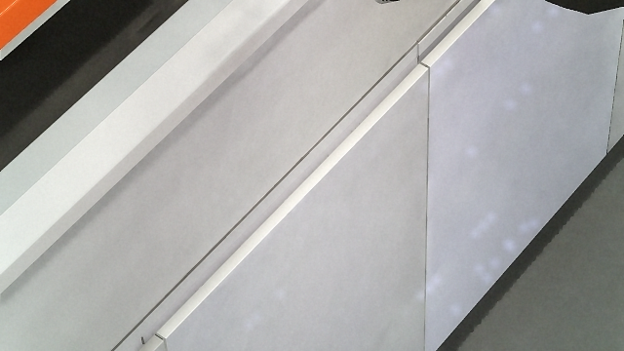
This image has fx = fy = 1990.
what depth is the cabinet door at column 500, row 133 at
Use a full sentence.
The distance between the lens and the cabinet door at column 500, row 133 is 2.07 meters.

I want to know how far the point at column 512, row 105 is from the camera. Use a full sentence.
From the viewpoint of this photo, the point at column 512, row 105 is 2.06 meters away.

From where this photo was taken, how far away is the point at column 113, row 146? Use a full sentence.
From the viewpoint of this photo, the point at column 113, row 146 is 1.47 meters away.

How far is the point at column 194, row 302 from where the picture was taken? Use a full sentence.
Measured from the camera, the point at column 194, row 302 is 1.68 meters away.

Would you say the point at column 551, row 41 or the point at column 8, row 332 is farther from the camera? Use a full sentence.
When the point at column 551, row 41 and the point at column 8, row 332 are compared by camera distance, the farther is the point at column 551, row 41.

